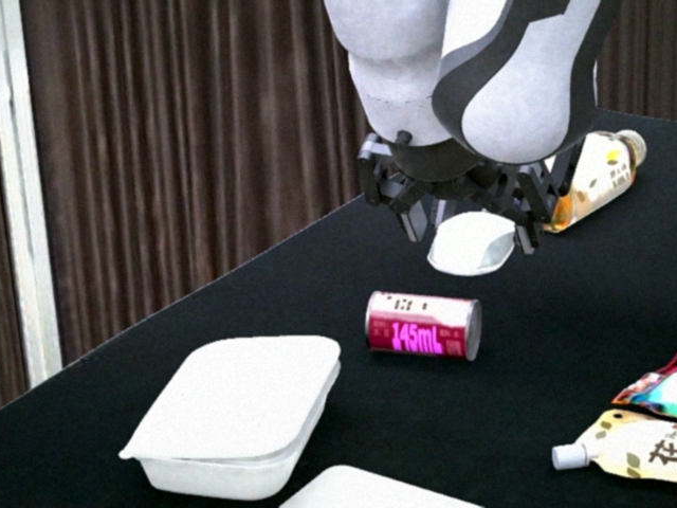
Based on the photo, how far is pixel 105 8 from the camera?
2.098 metres

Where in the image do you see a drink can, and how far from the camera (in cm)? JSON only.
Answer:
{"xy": [417, 318], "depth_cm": 143.0}

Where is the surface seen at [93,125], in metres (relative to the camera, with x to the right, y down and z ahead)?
(-0.306, -0.160, 2.150)

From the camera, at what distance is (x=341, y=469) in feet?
4.229

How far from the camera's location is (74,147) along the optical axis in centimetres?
215.6

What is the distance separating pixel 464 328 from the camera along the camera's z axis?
141.8 cm

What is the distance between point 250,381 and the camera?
4.353 feet

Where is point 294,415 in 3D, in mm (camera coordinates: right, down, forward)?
(-32, 118, 1260)

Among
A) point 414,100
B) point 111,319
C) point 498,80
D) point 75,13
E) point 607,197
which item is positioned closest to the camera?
point 498,80

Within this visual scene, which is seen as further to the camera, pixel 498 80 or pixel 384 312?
pixel 384 312

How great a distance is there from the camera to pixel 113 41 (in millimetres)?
2115

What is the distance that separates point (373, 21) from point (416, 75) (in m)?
0.059

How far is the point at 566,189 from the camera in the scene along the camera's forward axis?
1.377 metres

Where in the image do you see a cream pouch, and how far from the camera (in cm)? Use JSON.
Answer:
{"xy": [640, 433], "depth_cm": 128.9}

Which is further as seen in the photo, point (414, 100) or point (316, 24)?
point (316, 24)

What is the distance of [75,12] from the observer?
2092 mm

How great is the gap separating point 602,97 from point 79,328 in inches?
31.59

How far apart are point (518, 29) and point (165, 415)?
1.509 feet

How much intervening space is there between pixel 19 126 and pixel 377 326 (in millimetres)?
827
